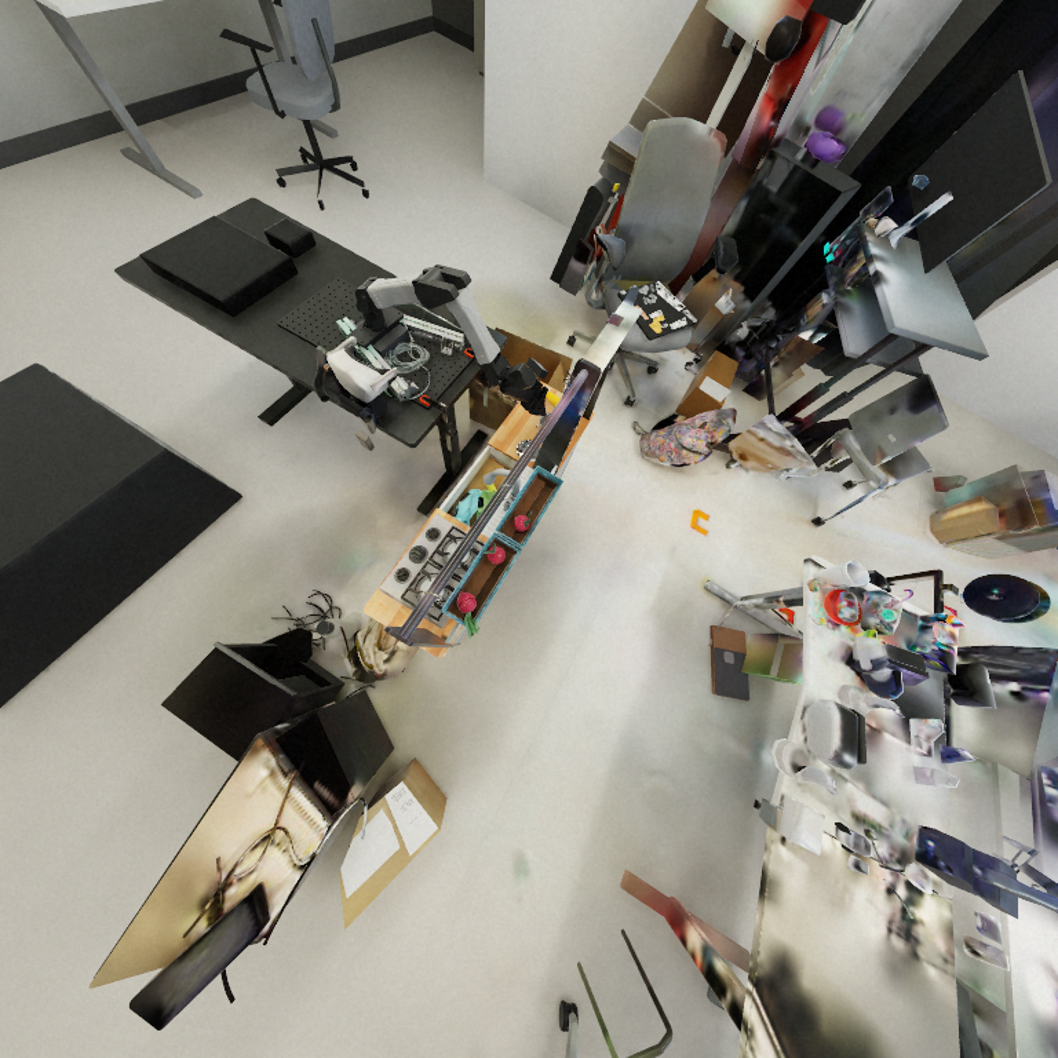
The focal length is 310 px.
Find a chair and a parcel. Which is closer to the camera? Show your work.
Chair: at (893, 448), depth: about 148.5 cm
Parcel: at (391, 835), depth: about 102.7 cm
Depths: 102.7 < 148.5
Answer: parcel
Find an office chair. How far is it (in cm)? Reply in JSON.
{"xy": [671, 148], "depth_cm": 136.9}
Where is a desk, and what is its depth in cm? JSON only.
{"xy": [937, 320], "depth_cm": 125.9}
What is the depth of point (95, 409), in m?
1.163
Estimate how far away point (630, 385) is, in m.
2.028
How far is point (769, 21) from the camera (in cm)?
132.6
